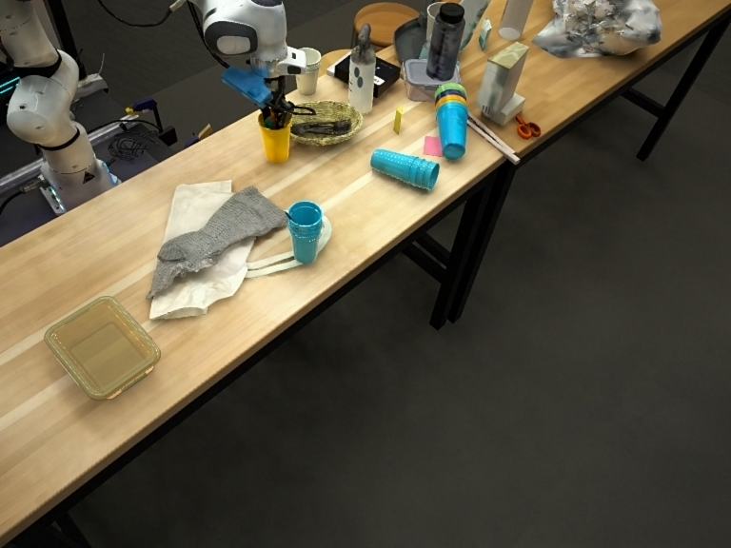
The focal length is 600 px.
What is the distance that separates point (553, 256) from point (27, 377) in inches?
86.12

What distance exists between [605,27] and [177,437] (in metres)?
1.999

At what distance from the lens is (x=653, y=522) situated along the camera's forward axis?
6.841 ft

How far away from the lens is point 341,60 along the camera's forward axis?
6.163 ft

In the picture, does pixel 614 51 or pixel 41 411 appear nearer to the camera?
pixel 41 411

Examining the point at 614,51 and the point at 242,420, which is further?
the point at 242,420

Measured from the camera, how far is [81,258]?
1393mm

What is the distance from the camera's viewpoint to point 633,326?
254.8cm

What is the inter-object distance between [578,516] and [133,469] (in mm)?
1545

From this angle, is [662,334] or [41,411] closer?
[41,411]

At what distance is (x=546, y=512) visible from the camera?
208.3cm

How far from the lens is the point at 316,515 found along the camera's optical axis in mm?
2030

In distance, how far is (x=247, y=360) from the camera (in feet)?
4.404

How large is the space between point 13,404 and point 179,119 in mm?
2219

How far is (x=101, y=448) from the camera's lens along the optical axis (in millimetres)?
1140

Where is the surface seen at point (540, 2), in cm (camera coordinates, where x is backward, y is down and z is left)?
(-220.5, -99.5, -64.0)

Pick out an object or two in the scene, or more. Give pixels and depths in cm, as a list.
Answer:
- gray cloth (229, 224): 145.3 cm
- rectangular box (507, 73): 159.4 cm
- upright blue cup (301, 213): 136.2 cm

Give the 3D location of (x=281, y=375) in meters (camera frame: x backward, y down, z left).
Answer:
(-2.318, 0.390, 0.324)
